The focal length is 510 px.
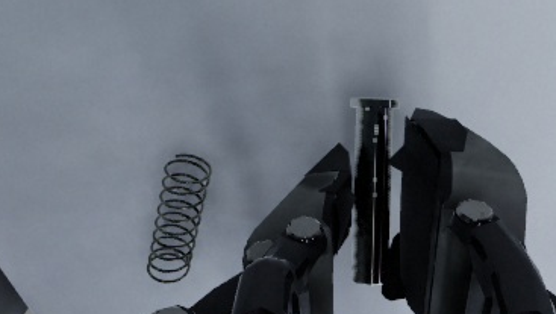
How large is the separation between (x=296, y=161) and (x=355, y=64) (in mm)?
45

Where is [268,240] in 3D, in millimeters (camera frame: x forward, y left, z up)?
(123, 2, -19)

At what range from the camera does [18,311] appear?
242mm

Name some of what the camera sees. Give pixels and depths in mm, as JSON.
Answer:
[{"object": "silver metal pin", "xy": [376, 113], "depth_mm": 153}]

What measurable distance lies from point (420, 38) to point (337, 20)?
0.101 ft

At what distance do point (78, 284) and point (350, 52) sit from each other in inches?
5.72

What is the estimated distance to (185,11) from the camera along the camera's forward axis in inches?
6.35

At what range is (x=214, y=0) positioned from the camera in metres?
0.16

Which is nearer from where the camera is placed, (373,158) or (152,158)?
(373,158)

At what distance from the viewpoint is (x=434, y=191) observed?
0.12 metres

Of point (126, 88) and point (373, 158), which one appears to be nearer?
point (373, 158)

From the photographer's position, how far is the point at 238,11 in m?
0.16

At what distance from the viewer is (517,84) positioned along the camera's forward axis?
183 millimetres

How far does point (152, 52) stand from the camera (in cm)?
16.8

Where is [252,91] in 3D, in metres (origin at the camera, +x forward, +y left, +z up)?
(0.179, 0.008, 0.023)

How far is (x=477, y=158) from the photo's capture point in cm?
11.3

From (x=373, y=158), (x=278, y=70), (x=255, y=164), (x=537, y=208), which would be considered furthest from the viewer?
(x=537, y=208)

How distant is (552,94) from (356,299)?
0.426ft
